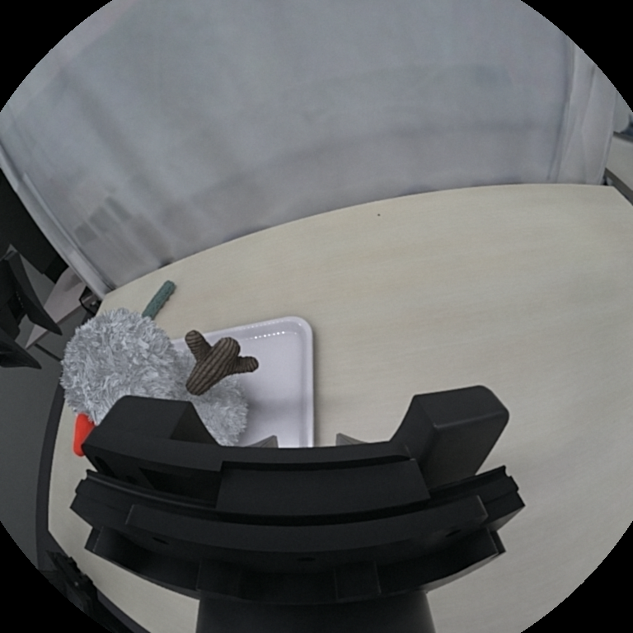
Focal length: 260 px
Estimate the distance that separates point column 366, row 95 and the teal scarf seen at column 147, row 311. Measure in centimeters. approx. 52.2 cm
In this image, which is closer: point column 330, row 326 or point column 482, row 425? point column 482, row 425
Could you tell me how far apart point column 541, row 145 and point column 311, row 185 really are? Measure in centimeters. approx. 47.3 cm
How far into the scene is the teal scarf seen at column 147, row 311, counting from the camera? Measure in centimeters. approx. 41.6 cm
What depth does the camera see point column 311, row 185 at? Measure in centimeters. approx. 42.2 cm
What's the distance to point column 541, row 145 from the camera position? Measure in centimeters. approx. 28.6 cm
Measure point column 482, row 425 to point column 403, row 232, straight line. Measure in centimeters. approx. 34.6 cm
